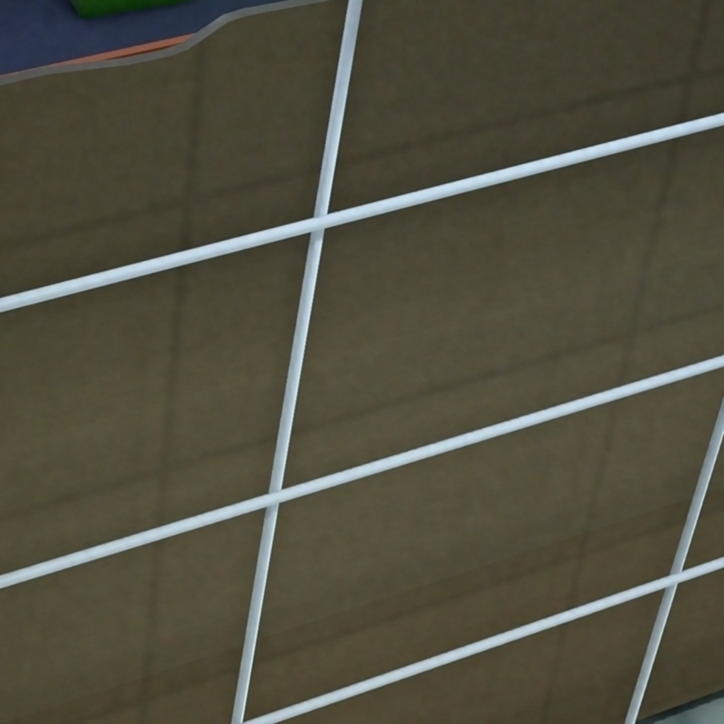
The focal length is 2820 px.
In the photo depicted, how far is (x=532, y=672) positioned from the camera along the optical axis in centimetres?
67.0

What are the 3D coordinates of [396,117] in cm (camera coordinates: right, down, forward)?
(0.7, -4.6, 52.6)

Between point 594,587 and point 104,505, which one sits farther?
point 594,587

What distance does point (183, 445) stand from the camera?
1.817 ft

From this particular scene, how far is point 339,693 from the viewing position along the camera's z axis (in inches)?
23.14

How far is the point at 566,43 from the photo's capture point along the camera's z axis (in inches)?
21.16

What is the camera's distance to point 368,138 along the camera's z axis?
526 millimetres

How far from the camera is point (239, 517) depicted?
577mm

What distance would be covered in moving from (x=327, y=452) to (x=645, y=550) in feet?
0.375

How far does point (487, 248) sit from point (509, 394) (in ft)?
0.149

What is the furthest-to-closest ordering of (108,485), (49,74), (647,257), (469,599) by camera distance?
(469,599) → (647,257) → (108,485) → (49,74)

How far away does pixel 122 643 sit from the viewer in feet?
1.912

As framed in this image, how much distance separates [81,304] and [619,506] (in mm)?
176

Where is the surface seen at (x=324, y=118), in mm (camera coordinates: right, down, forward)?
(-7, -45, 517)

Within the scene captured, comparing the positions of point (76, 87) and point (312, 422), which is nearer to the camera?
point (76, 87)

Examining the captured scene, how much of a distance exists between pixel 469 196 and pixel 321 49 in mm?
59

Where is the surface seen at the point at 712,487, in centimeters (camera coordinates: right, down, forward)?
(8.2, 2.9, 66.0)

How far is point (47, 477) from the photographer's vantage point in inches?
21.23

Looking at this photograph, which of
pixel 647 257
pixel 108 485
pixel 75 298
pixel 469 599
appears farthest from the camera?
pixel 469 599

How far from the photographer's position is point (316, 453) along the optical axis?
22.69 inches

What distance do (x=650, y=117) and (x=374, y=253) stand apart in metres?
0.064

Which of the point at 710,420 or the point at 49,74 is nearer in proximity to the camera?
the point at 49,74

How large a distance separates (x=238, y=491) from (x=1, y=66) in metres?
1.713
